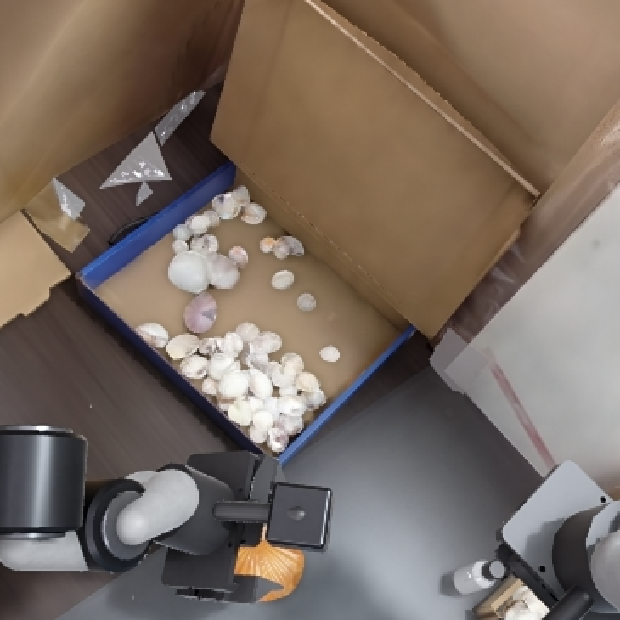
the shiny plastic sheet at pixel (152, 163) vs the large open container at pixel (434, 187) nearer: The large open container
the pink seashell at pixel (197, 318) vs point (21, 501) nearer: Point (21, 501)
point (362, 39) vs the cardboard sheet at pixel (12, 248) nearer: Point (362, 39)
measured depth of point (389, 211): 70.2 centimeters
